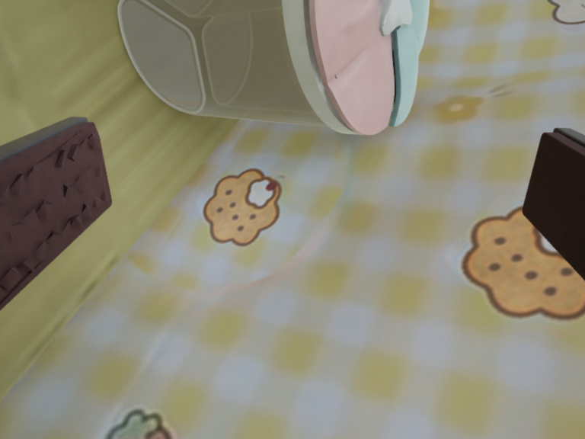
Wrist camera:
(1) Checking: how far is the surface at (192, 165) from my camera right now?
Solution: The depth of the surface at (192, 165) is 32.9 centimetres.
(2) Give me the depth of the surface at (58, 253).
Solution: The depth of the surface at (58, 253) is 8.2 centimetres.
(3) What's the distance to the surface at (534, 171) from the camera position?
Solution: Relative to the camera, the surface at (534, 171) sits at a depth of 9.0 centimetres.
(4) Please determine how far apart the surface at (58, 253) and the surface at (192, 165) are.
Solution: The surface at (192, 165) lies at a distance from the surface at (58, 253) of about 25.3 centimetres.
(5) Is the surface at (142, 168) nearer the camera than the surface at (566, 241) is? (Y/N)
Solution: N
(6) Find the distance between the surface at (119, 154) and the camera.
Solution: The surface at (119, 154) has a depth from the camera of 27.9 centimetres.
(7) How far off is the surface at (198, 158) from whoever took this picture?
Solution: The z-distance from the camera to the surface at (198, 158) is 33.3 centimetres.
